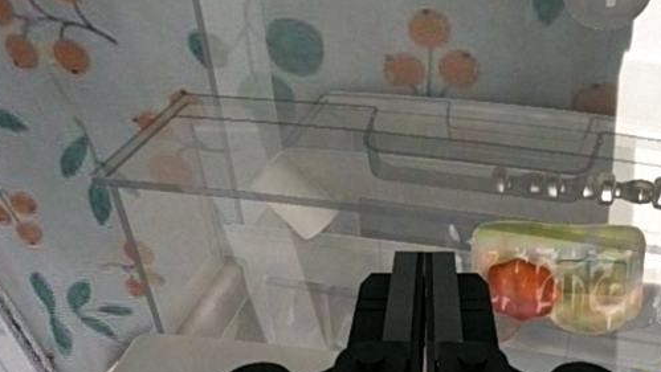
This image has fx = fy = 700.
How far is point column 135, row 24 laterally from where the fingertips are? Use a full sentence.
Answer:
Taken left-right from the claw, point column 135, row 24 is located 158 millimeters to the left.
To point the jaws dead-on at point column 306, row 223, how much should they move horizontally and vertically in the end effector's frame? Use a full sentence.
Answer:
To center point column 306, row 223 on the tool axis, the gripper moves 40 millimeters to the left and 17 millimeters down.
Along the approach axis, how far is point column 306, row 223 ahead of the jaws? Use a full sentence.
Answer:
Ignoring sideways offset, point column 306, row 223 is ahead of the fingertips along the gripper's pointing direction by 75 millimeters.
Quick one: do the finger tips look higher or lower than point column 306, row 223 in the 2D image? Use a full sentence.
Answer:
The finger tips are lower in the 2D image.
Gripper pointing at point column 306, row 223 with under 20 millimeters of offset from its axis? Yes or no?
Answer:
No
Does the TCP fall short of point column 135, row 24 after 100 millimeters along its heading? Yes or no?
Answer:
Yes
